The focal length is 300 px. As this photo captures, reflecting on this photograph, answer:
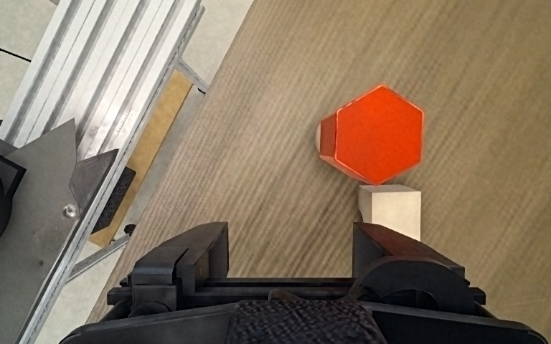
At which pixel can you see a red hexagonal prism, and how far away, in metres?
(354, 140), 0.130 metres

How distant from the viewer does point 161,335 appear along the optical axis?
6.1cm

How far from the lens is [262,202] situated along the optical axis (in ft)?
0.673

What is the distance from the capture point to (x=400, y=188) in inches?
7.48

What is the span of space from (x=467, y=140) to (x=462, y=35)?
70mm

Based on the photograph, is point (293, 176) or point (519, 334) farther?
point (293, 176)

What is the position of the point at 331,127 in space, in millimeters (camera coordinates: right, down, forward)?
(26, -21, 139)

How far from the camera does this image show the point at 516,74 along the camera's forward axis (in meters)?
0.200

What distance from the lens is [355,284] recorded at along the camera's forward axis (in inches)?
2.79

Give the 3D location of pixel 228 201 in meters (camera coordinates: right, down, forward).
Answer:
(-0.032, 0.020, 0.205)

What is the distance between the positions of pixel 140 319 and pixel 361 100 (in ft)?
0.368

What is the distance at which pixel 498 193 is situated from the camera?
20.7 cm

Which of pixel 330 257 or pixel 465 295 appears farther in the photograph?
pixel 330 257

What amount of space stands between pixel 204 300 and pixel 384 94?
10.7cm

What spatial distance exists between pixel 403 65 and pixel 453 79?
0.036 meters

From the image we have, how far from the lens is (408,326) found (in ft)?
0.199

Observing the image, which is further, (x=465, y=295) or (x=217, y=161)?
(x=217, y=161)

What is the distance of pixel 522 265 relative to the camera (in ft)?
0.694
